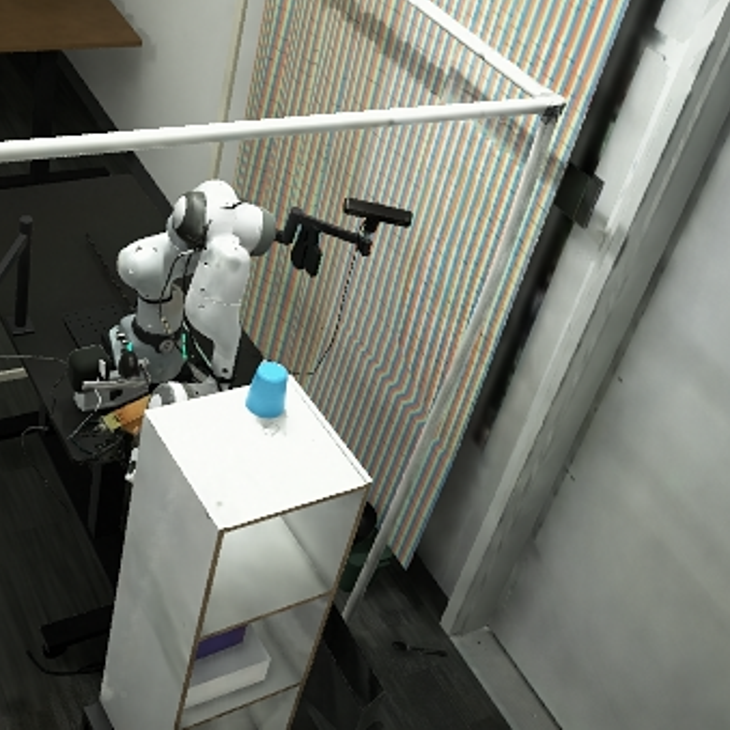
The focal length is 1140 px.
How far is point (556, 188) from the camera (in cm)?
269.4
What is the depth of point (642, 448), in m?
2.87
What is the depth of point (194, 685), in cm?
224.2
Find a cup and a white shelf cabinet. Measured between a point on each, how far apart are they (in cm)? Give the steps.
Cup: at (263, 399), depth ≈ 208.6 cm
White shelf cabinet: at (237, 539), depth ≈ 225.7 cm
Offset in the image plane ≈ 29.6 cm
Depth offset = 225.7 - 208.6 = 17.1 cm
Total distance = sqrt(offset in the image plane^2 + depth offset^2) = sqrt(29.6^2 + 17.1^2) = 34.2 cm
